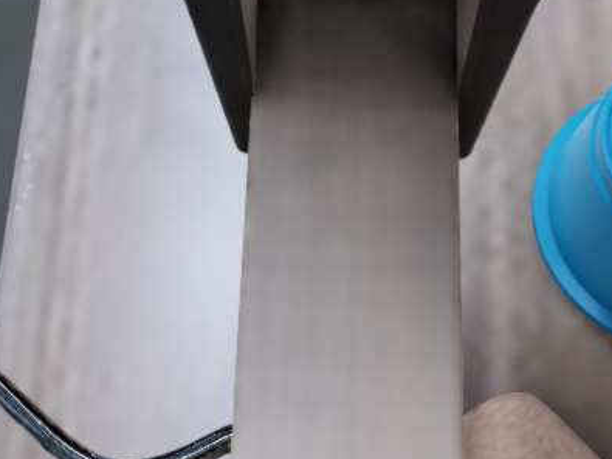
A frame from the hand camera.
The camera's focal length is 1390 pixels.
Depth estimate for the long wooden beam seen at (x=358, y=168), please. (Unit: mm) Around 178 mm.
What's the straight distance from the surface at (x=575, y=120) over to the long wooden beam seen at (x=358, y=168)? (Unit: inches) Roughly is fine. Estimated: 8 in.
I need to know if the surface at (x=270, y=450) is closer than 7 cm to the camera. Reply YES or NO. NO
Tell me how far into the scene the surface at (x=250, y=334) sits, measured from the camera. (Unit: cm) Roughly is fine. The depth is 17 cm.
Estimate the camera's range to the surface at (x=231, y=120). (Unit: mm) The depth is 188 mm.
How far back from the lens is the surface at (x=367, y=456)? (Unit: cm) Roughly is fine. Depth: 16 cm.
